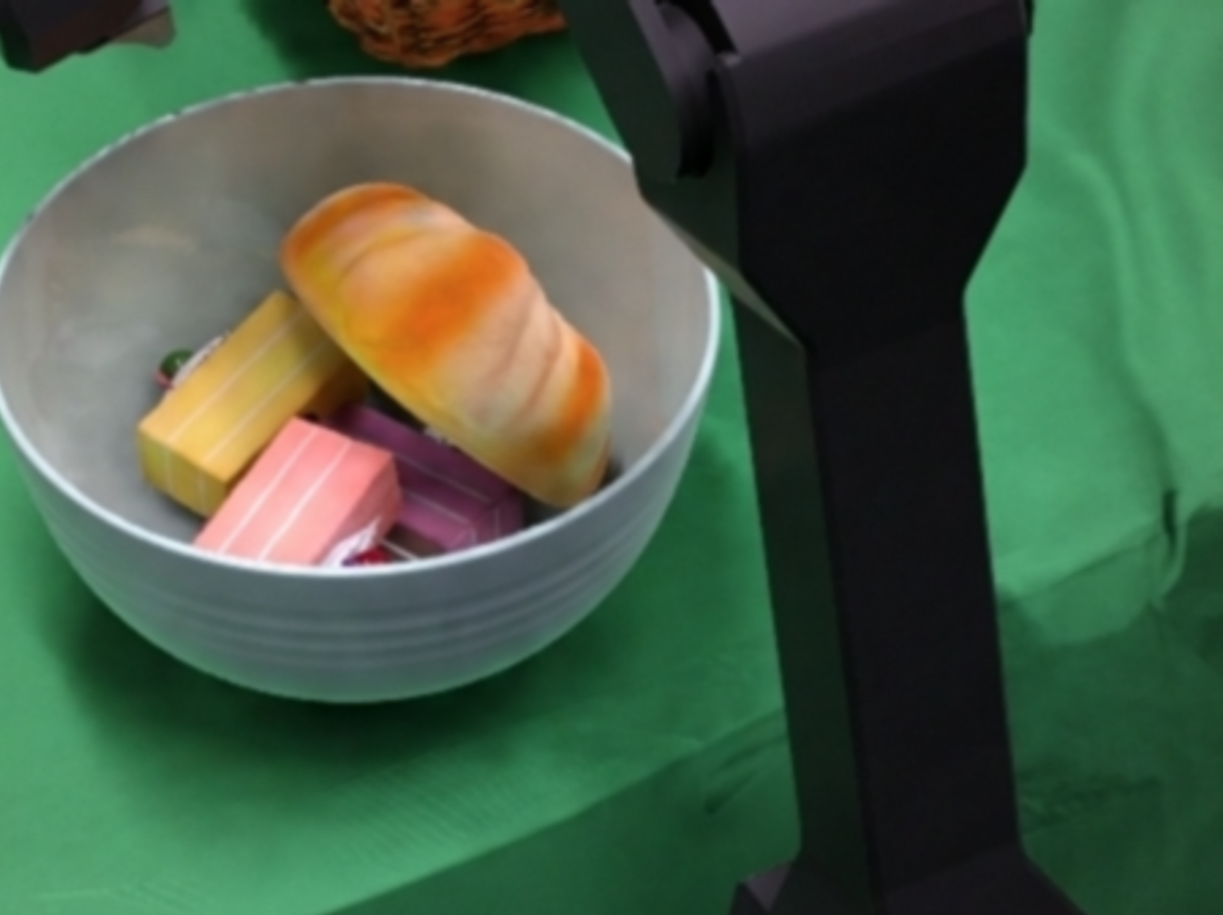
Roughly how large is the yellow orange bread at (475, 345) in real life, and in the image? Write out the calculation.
Real size ≈ 10.6 cm
Opposite edges: (327, 197), (603, 473)
Size in pixels = √((603 − 327)² + (473 − 197)²) = 390 px
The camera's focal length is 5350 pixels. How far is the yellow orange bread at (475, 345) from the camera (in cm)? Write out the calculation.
Depth = focal length × real size ÷ size in pixels = 5350 × 10.6 ÷ 390 = 145.4 cm
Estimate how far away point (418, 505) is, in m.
1.474
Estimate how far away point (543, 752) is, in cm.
145.2
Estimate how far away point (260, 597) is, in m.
1.378
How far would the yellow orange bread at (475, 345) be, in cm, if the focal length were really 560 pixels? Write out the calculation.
Depth = focal length × real size ÷ size in pixels = 560 × 10.6 ÷ 390 = 15.2 cm
